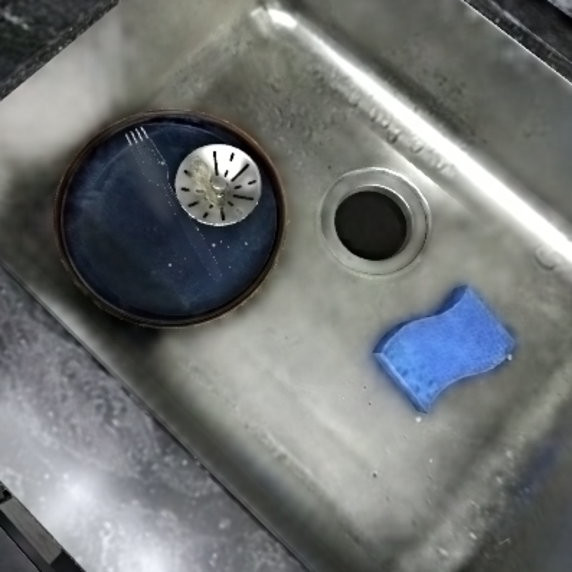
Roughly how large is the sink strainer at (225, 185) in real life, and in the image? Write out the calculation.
True size ≈ 8.3 cm
Opposite edges: (175, 185), (261, 185)
Apparent size = 261 - 175 = 86 px
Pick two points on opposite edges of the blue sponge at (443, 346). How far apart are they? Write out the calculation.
True size ≈ 11.7 cm
Opposite edges: (394, 380), (492, 314)
Apparent size = √((492 - 394)² + (380 - 314)²) = 118 px
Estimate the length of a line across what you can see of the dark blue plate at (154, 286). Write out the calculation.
True size ≈ 22.4 cm
Opposite edges: (53, 219), (287, 219)
Apparent size = 287 - 53 = 234 px
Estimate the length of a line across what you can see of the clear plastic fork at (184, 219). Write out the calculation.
True size ≈ 9.7 cm
Opposite edges: (160, 178), (208, 260)
Apparent size = √((208 - 160)² + (260 - 178)²) = 95 px
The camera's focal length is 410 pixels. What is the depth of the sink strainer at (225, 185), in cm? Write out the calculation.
Distance from the camera = focal length × true size / apparent size = 410 × 8.3 / 86 = 39.6 cm
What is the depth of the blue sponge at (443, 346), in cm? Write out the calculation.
Distance from the camera = focal length × true size / apparent size = 410 × 11.7 / 118 = 40.7 cm
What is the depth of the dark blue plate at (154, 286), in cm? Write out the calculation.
Distance from the camera = focal length × true size / apparent size = 410 × 22.4 / 234 = 39.2 cm
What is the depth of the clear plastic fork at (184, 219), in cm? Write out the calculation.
Distance from the camera = focal length × true size / apparent size = 410 × 9.7 / 95 = 41.9 cm
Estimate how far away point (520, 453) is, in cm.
38.6
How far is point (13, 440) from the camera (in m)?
0.246
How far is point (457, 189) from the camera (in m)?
0.442
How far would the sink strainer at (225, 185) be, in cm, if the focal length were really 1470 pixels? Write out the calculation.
Distance from the camera = focal length × true size / apparent size = 1470 × 8.3 / 86 = 141.9 cm
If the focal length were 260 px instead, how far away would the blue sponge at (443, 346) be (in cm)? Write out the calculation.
Distance from the camera = focal length × true size / apparent size = 260 × 11.7 / 118 = 25.8 cm
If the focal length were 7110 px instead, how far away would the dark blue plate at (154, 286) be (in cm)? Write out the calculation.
Distance from the camera = focal length × true size / apparent size = 7110 × 22.4 / 234 = 680.6 cm
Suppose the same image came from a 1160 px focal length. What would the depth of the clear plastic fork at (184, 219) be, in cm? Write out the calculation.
Distance from the camera = focal length × true size / apparent size = 1160 × 9.7 / 95 = 118.4 cm
